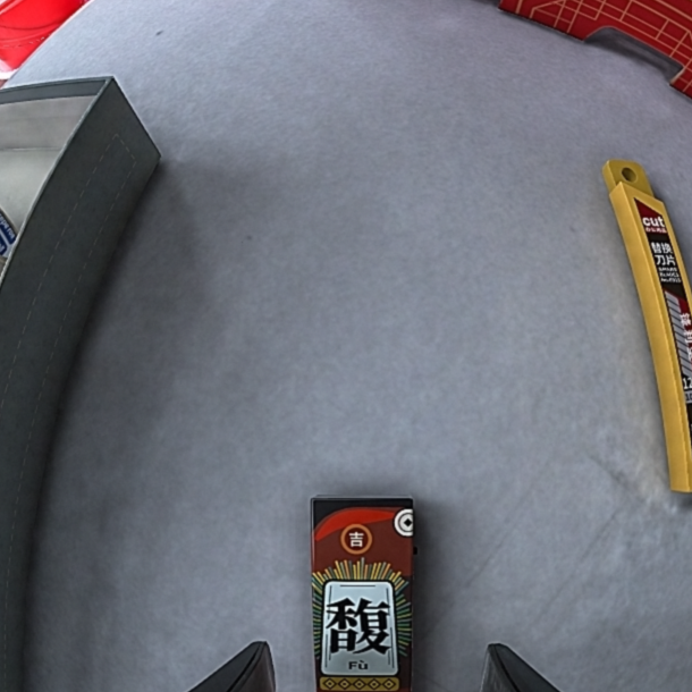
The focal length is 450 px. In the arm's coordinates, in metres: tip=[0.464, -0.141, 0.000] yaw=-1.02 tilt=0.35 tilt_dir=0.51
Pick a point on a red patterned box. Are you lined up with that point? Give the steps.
Red patterned box: pixel (372, 554)
Spot straight below the gripper: (374, 649)
Error right in the image ≈ 0.000 m
Error up in the image ≈ 0.025 m
Image right, in the arm's axes = (cos(yaw), sin(yaw)) = (cos(-1.02), sin(-1.02)) = (0.523, -0.852)
Image up, in the arm's axes = (-sin(yaw), cos(yaw)) = (0.852, 0.523)
Move = error right · image right + error up · image up = 0.000 · (0.523, -0.852) + 0.025 · (0.852, 0.523) = (0.021, 0.013) m
Target = tip + move = (0.464, -0.141) + (0.021, 0.013) = (0.485, -0.128) m
Length of the move = √(0.021² + 0.013²) = 0.025 m
Lined up (within 0.02 m)? 0.025 ≥ 0.02, so no
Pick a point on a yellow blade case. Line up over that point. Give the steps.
Yellow blade case: pixel (673, 352)
Spot straight below the gripper: (374, 649)
Error right in the image ≈ 0.083 m
Error up in the image ≈ 0.074 m
Image right, in the arm's axes = (cos(yaw), sin(yaw)) = (cos(-1.02), sin(-1.02)) = (0.523, -0.852)
Image up, in the arm's axes = (-sin(yaw), cos(yaw)) = (0.852, 0.523)
Move = error right · image right + error up · image up = 0.083 · (0.523, -0.852) + 0.074 · (0.852, 0.523) = (0.106, -0.032) m
Target = tip + move = (0.464, -0.141) + (0.106, -0.032) = (0.570, -0.173) m
Length of the move = √(0.106² + (-0.032)²) = 0.111 m
Lined up already (within 0.02 m)? 0.111 ≥ 0.02, so no
